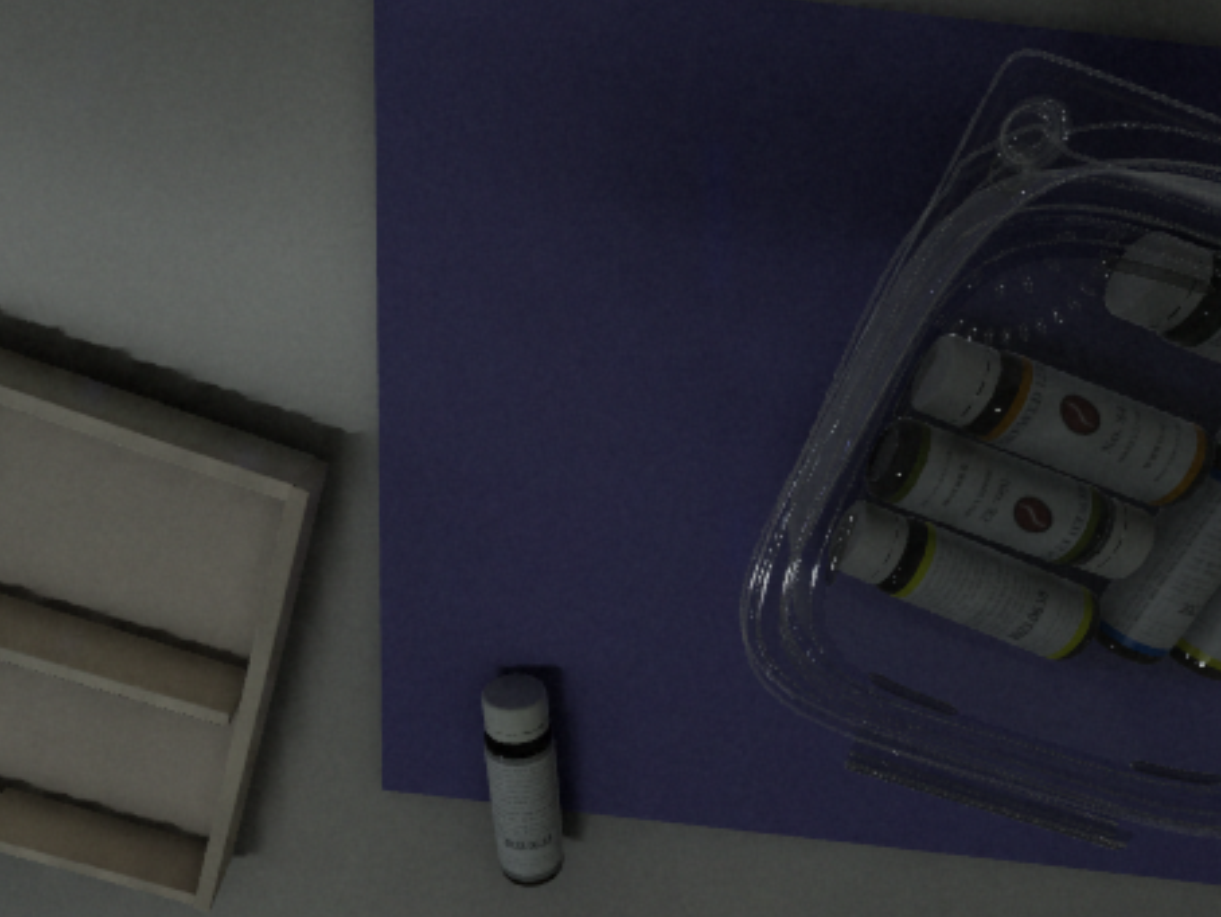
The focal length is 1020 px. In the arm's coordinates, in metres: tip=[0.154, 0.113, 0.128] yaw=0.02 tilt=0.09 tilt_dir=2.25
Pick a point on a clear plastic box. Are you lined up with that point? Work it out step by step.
Clear plastic box: pixel (1028, 627)
Where the gripper would land: (584, 382)
Error right in the picture ≈ 0.112 m
Error up in the picture ≈ -0.039 m
Picture right, in the arm's axes = (cos(yaw), sin(yaw)) = (cos(0.02), sin(0.02)) = (1.000, 0.020)
Picture up, in the arm's axes = (-sin(yaw), cos(yaw)) = (-0.020, 1.000)
Move = error right · picture right + error up · picture up = 0.112 · (1.000, 0.020) + (-0.039) · (-0.020, 1.000) = (0.113, -0.037) m
Goal = tip + move = (0.154, 0.113) + (0.113, -0.037) = (0.267, 0.076) m
Distance to move = √(0.113² + (-0.037)²) = 0.119 m
Lined up (within 0.02 m)? 0.119 ≥ 0.02, so no
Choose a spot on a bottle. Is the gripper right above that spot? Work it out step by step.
Bottle: pixel (528, 762)
Where the gripper would land: (584, 382)
Error right in the picture ≈ -0.016 m
Error up in the picture ≈ -0.121 m
Picture right, in the arm's axes = (cos(yaw), sin(yaw)) = (cos(0.02), sin(0.02)) = (1.000, 0.020)
Picture up, in the arm's axes = (-sin(yaw), cos(yaw)) = (-0.020, 1.000)
Move = error right · picture right + error up · picture up = -0.016 · (1.000, 0.020) + (-0.121) · (-0.020, 1.000) = (-0.014, -0.121) m
Goal = tip + move = (0.154, 0.113) + (-0.014, -0.121) = (0.140, -0.008) m
Distance to move = √((-0.014)² + (-0.121)²) = 0.122 m
Lined up (within 0.02 m)? 0.122 ≥ 0.02, so no
